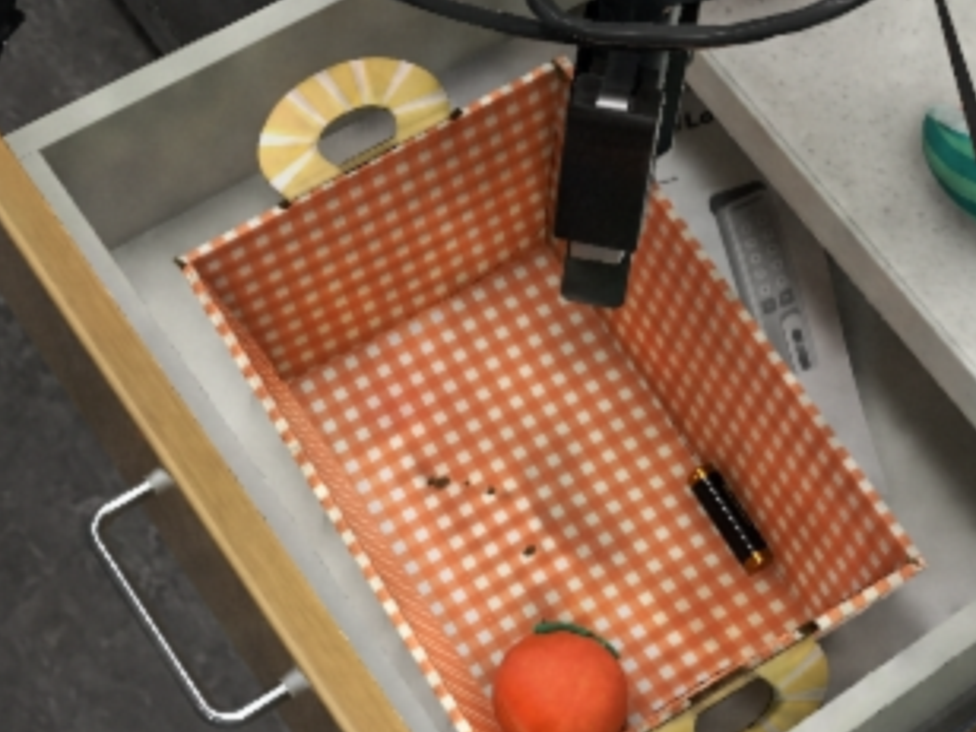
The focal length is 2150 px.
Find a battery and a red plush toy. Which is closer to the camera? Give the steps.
Battery: at (705, 492), depth ≈ 89.3 cm
Red plush toy: at (559, 676), depth ≈ 81.1 cm
Depths: 81.1 < 89.3
Answer: red plush toy
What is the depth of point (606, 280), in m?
0.712
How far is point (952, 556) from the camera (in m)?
0.920
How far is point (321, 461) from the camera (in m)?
0.836
